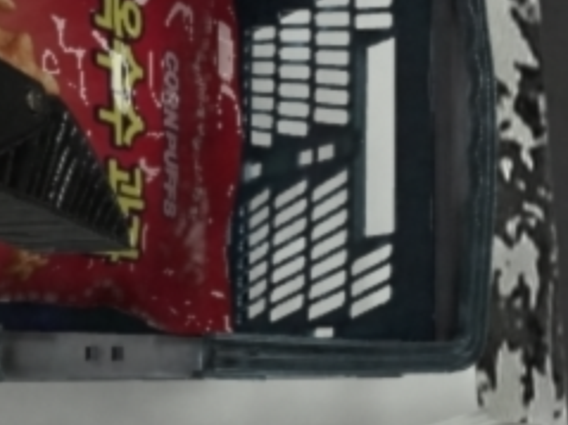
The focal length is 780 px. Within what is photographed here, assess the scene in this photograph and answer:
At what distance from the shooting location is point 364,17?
51.4cm

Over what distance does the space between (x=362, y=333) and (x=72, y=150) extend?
0.179m

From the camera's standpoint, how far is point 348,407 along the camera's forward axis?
459 millimetres

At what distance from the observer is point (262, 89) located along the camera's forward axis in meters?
0.451

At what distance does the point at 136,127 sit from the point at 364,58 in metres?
0.107

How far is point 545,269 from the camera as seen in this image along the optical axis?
197.2cm

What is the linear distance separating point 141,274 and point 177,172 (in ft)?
0.149

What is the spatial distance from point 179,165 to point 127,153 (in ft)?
0.103

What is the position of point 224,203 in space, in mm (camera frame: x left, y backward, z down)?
(27, -375, -4)

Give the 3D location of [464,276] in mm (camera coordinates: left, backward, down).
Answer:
(-67, -284, 24)

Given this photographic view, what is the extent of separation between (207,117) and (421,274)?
124mm

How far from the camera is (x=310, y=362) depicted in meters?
0.237

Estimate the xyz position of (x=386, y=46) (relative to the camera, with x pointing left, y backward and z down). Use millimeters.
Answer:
(-69, -524, -109)

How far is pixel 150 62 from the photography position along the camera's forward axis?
324 millimetres

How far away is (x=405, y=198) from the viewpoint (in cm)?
31.8

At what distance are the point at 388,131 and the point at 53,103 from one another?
365mm

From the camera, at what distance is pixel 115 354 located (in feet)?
0.686

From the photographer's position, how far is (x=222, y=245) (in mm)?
378
